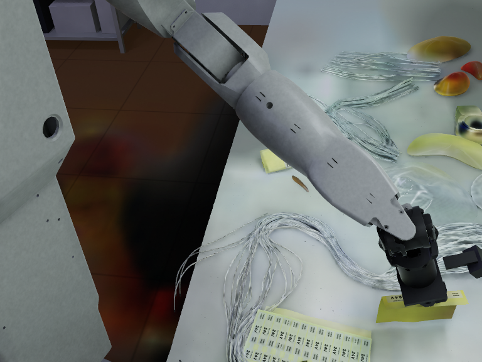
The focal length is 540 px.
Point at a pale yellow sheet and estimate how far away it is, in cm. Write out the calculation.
Location: (315, 320)
Edges: (274, 309), (370, 334)
Apparent size = √((370 − 274)² + (334 − 309)²) = 99 px
Real size ≈ 18.9 cm
Depth = focal length × real size ÷ apparent size = 540 × 18.9 ÷ 99 = 103.1 cm
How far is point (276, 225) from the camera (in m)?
1.249
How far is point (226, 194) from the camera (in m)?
1.351
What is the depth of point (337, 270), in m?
1.140
